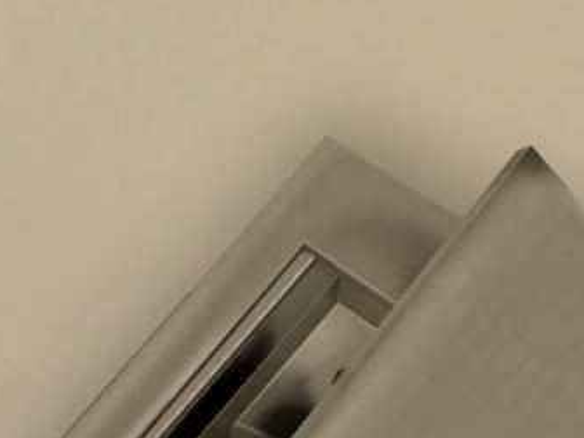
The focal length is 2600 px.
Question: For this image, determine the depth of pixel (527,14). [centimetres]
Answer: About 34.8 cm.

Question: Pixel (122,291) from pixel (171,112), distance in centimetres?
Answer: Looks like 2.7 cm.

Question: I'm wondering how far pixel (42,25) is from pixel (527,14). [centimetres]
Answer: They're about 6.5 cm apart.

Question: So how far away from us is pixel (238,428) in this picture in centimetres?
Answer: Close to 32.2 cm.

